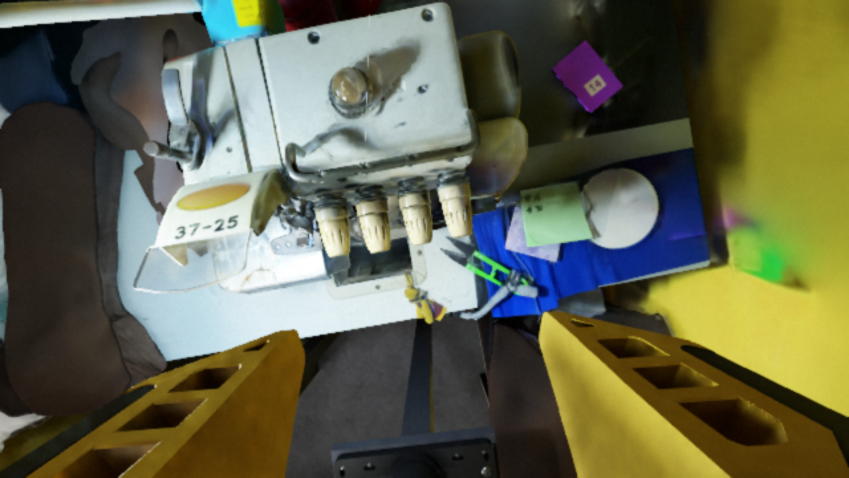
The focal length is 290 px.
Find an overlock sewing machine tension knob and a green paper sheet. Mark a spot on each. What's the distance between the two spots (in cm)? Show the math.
Overlock sewing machine tension knob: pixel (333, 221), depth ≈ 19.6 cm
Green paper sheet: pixel (561, 213), depth ≈ 35.7 cm
Difference across the image ≈ 22.9 cm
Depth difference = 35.7 - 19.6 = 16.1 cm
Total distance = sqrt(difference across the image^2 + depth difference^2) = sqrt(22.9^2 + 16.1^2) = 28.0 cm
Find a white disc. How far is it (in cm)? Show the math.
Location: (624, 193)
Edge pixels: (614, 168), (628, 246)
Size in pixels = sqrt((628 - 614)^2 + (246 - 168)^2) = 79 px
True size ≈ 9.8 cm
Depth = focal length * true size / size in pixels = 290 * 9.8 / 79 = 36.0 cm
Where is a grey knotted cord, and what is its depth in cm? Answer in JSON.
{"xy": [478, 314], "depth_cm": 37.2}
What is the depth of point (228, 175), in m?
0.18
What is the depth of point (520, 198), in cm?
35.9
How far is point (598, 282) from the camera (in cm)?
37.5
